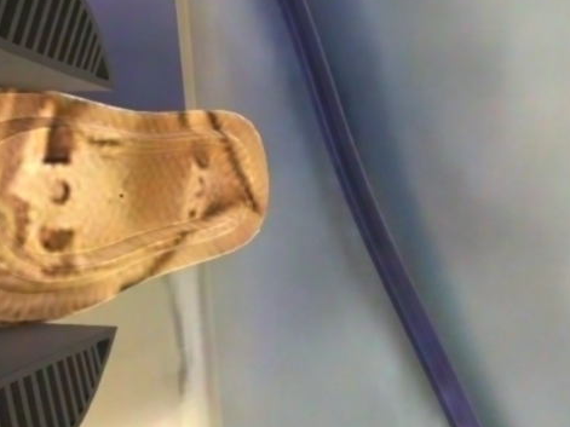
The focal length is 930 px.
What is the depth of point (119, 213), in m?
0.191
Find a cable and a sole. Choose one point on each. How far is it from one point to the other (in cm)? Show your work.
Cable: at (298, 28), depth ≈ 25.0 cm
Sole: at (56, 172), depth ≈ 18.0 cm
Gap in the image plane ≈ 5.3 cm
Depth gap = 25.0 - 18.0 = 7.0 cm
Total distance = √(gap in the image plane² + depth gap²) = √(5.3² + 7.0²) = 8.8 cm
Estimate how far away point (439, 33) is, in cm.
24.0
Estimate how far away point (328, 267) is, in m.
0.264
